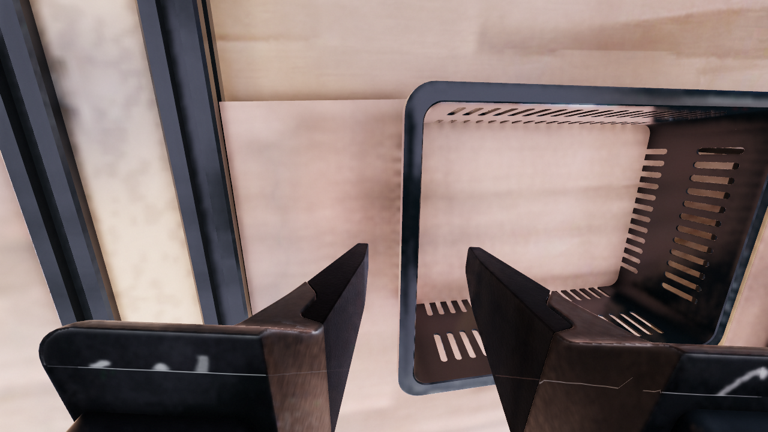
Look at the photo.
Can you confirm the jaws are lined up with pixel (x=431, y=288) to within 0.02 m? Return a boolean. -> False
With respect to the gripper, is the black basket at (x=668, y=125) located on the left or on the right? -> Right, as far as I can tell.
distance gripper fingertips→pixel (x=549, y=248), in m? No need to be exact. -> About 0.10 m.
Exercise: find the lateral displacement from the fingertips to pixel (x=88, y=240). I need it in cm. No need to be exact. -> Should be 13 cm to the left.
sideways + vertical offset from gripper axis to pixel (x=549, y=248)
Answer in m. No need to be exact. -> Aligning the claw with pixel (x=549, y=248) in gripper coordinates takes 0.08 m to the right and 0.03 m down.
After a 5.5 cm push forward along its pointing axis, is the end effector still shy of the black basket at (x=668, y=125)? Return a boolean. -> True
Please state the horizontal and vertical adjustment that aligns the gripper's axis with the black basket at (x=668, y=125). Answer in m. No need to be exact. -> Shift 0.13 m to the right and 0.04 m up.
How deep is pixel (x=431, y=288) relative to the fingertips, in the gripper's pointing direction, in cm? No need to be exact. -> It's 4 cm.
